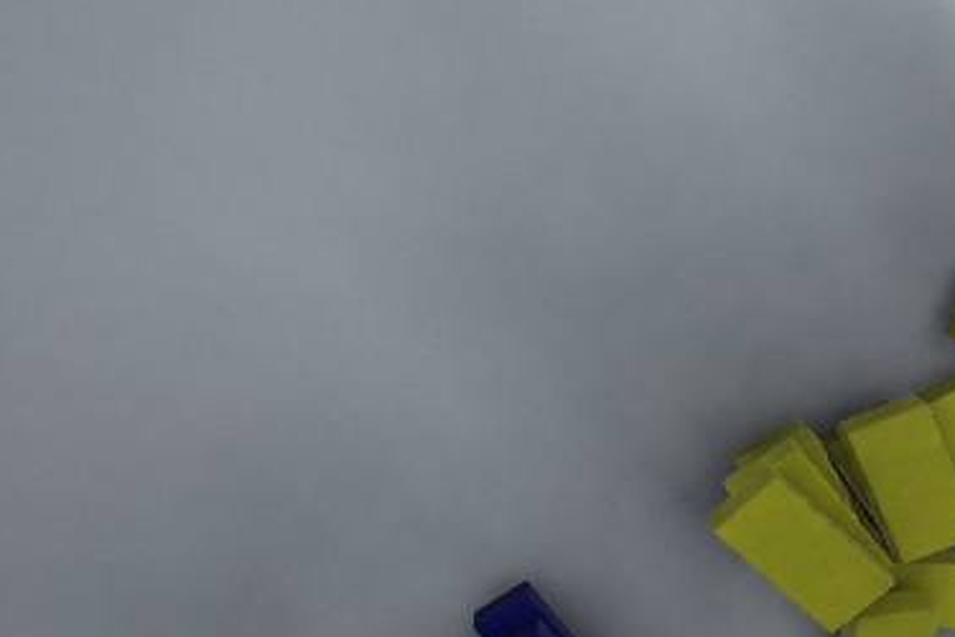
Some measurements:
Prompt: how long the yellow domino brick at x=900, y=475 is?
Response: 4.2 centimeters.

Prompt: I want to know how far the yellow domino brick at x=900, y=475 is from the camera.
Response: 16.8 centimeters.

